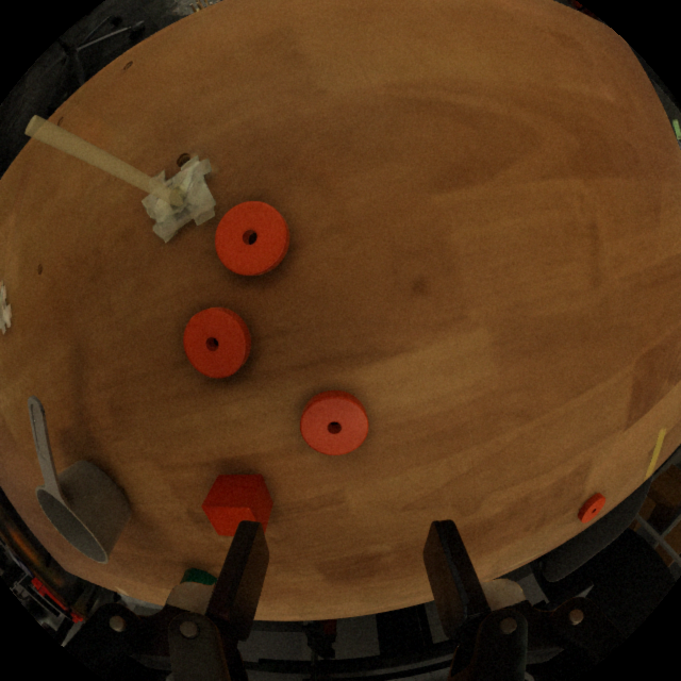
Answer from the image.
Under 10 in from the camera, the white peg stand seen at (188, 186)?
Yes.
distance from camera to the grey measuring scoop seen at (62, 498)?
Approximately 4.4 in.
How far does the camera sit from point (343, 331)?
Approximately 5.8 in.
Tell me how far into the scene the red toy cube seen at (227, 504) sits, measured from the camera.
Approximately 5.4 in.
how far is it point (321, 140) to the white peg stand seen at (188, 186)
Approximately 3.0 in.
So how far is the grey measuring scoop seen at (62, 498) from point (126, 111)?
Approximately 10.9 in.
What distance is point (169, 546) from the camera at?
Approximately 7.5 in.
The red toy cube seen at (227, 504) and point (233, 261): distance?
Approximately 5.3 in.
